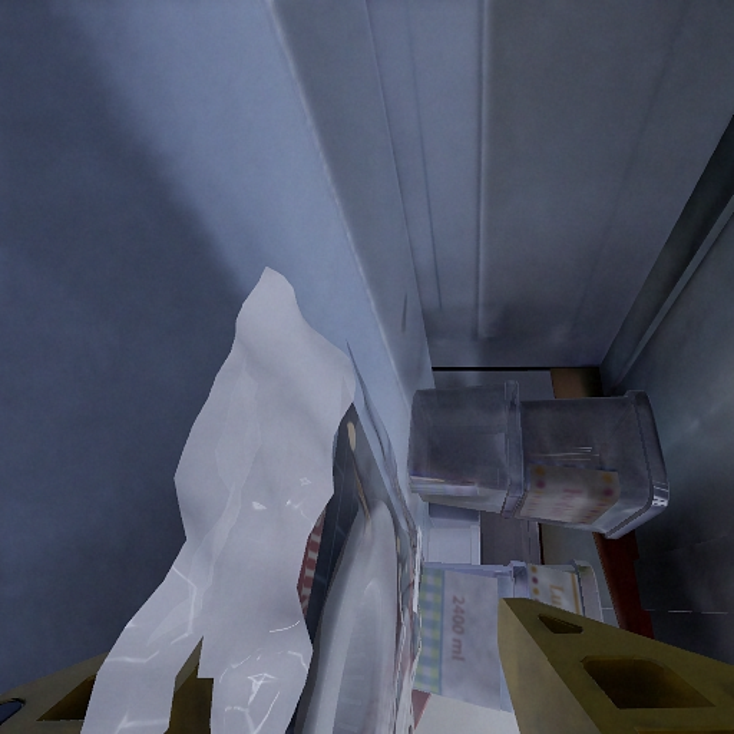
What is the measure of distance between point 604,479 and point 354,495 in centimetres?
42.4

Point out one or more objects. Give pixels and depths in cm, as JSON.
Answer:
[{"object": "clear container", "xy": [565, 449], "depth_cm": 45.5}]

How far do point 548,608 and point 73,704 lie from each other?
0.074m

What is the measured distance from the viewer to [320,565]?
0.252ft

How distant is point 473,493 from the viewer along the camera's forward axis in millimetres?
494

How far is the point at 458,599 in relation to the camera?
0.429 m

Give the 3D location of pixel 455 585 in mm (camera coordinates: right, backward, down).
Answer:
(96, -436, 238)

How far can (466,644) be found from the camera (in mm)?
408

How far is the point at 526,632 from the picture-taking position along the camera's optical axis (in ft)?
0.211

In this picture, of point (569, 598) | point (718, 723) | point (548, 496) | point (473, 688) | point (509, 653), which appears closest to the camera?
point (718, 723)

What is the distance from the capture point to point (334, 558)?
0.086 metres

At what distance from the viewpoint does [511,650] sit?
7.3 centimetres

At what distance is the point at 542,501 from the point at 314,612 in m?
0.476

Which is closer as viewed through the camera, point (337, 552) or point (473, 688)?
point (337, 552)

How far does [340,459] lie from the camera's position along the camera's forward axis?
3.57 inches

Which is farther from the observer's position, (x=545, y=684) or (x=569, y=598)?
(x=569, y=598)

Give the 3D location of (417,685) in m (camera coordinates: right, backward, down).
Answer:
(0.052, -0.410, 0.327)
